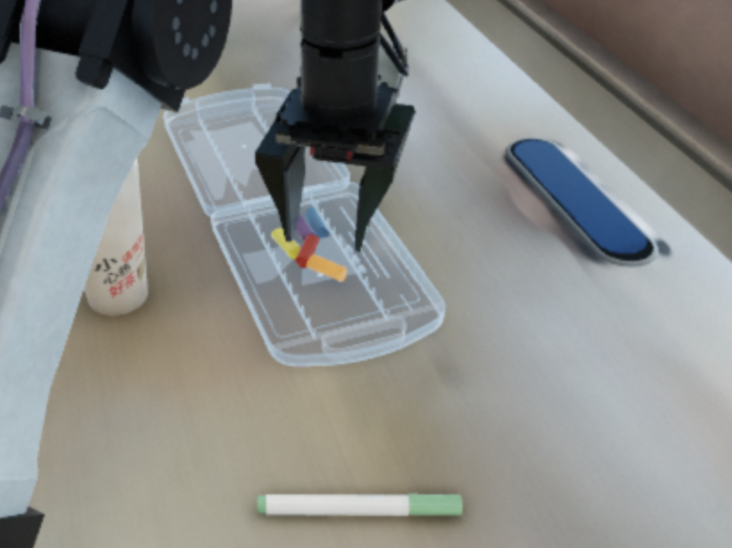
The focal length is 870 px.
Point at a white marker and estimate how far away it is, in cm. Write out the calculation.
Location: (400, 509)
Endpoints: (257, 505), (408, 505)
Size in the image = 408 - 257 = 151 px
Physical size ≈ 9.3 cm
Depth = focal length * physical size / size in the image = 870 * 9.3 / 151 = 53.6 cm
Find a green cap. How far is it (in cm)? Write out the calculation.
Location: (416, 507)
Endpoints: (408, 504), (461, 504)
Size in the image = 461 - 408 = 53 px
Physical size ≈ 3.2 cm
Depth = focal length * physical size / size in the image = 870 * 3.2 / 53 = 52.5 cm
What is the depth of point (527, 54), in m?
0.82
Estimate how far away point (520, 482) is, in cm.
55.7
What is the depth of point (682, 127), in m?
0.63
